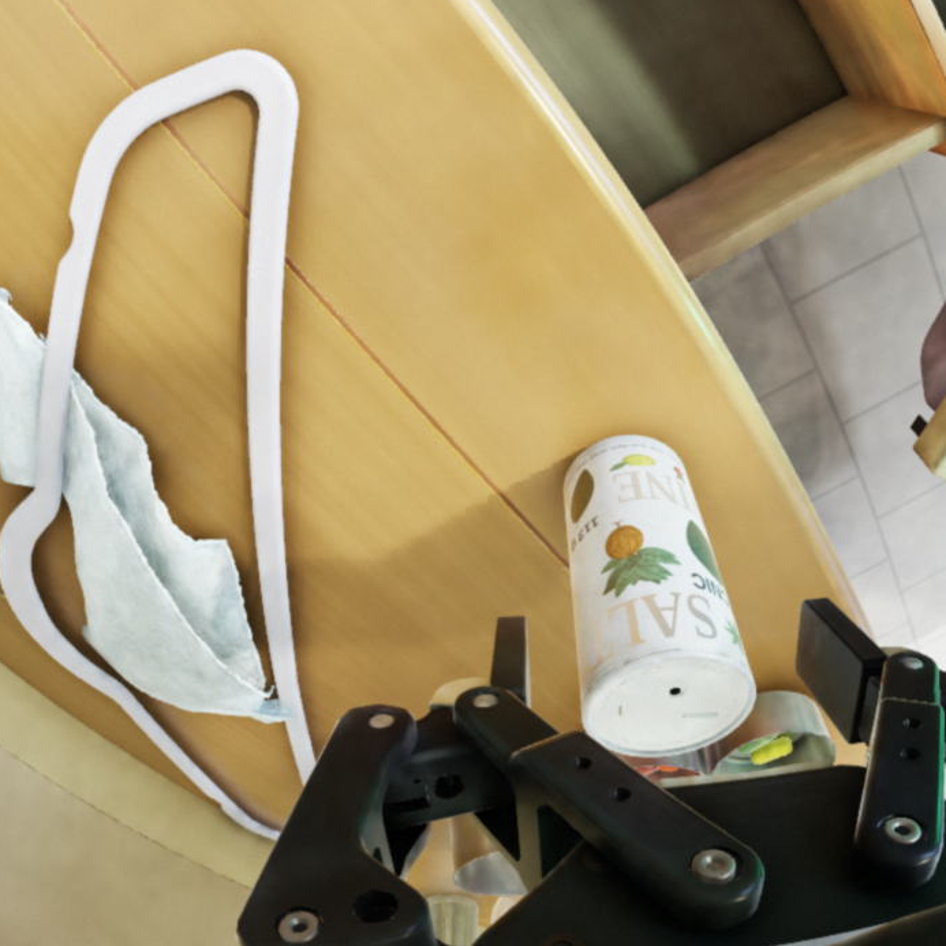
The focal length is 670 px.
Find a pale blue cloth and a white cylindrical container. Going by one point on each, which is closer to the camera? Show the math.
Pale blue cloth: pixel (154, 617), depth ≈ 21.5 cm
White cylindrical container: pixel (672, 640), depth ≈ 14.2 cm
Depths: 14.2 < 21.5
Closer to the camera: white cylindrical container
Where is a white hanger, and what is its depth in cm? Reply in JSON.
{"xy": [186, 92], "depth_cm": 13.4}
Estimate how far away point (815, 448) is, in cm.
127.1
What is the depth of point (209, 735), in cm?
30.9
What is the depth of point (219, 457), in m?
0.208
